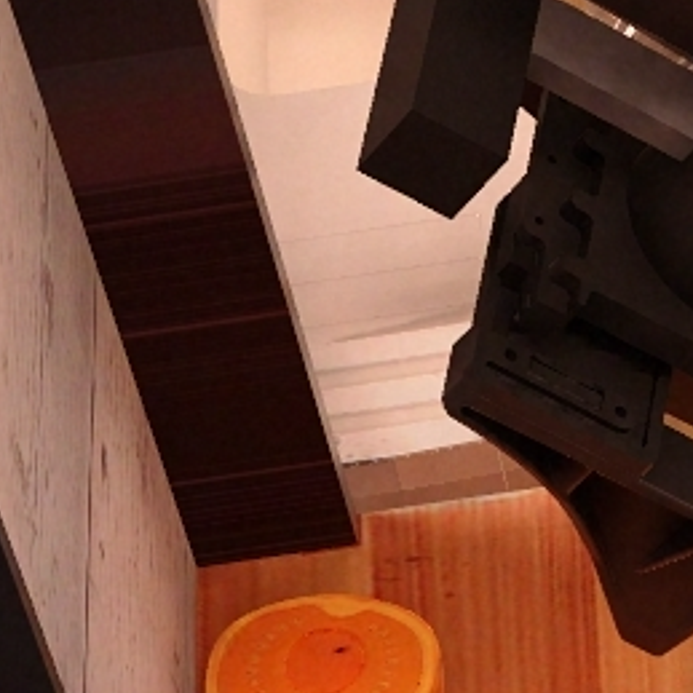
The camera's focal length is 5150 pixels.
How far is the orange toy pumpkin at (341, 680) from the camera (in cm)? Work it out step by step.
Real size ≈ 6.5 cm
Endpoints: (209, 665), (443, 692)
Size in the image = √((443 − 209)² + (692 − 665)²) = 236 px
Depth = focal length × real size / size in the image = 5150 × 6.5 / 236 = 141.8 cm
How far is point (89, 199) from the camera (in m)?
1.313
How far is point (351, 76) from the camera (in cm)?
162.9
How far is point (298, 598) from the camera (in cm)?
140.7
